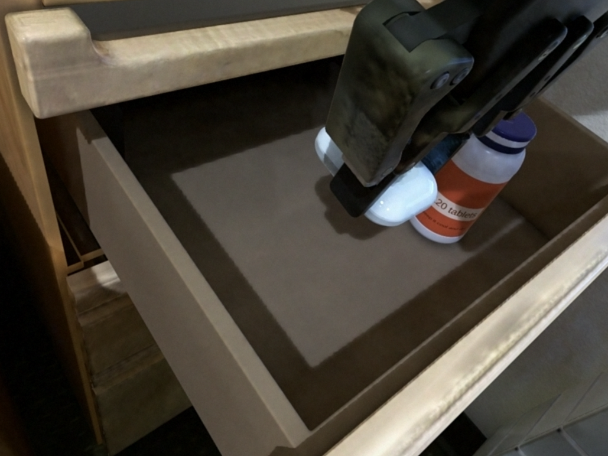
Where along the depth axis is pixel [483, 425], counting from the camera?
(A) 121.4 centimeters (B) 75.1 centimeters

(B)

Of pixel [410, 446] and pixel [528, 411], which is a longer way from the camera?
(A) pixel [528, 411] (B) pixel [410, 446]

(A)

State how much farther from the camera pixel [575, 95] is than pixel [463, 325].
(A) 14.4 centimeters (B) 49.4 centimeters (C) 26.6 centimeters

(C)

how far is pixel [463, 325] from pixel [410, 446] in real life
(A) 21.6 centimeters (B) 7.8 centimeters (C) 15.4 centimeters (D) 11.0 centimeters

(B)

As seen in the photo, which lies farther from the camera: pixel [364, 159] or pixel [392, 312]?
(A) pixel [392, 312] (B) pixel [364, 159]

(A)

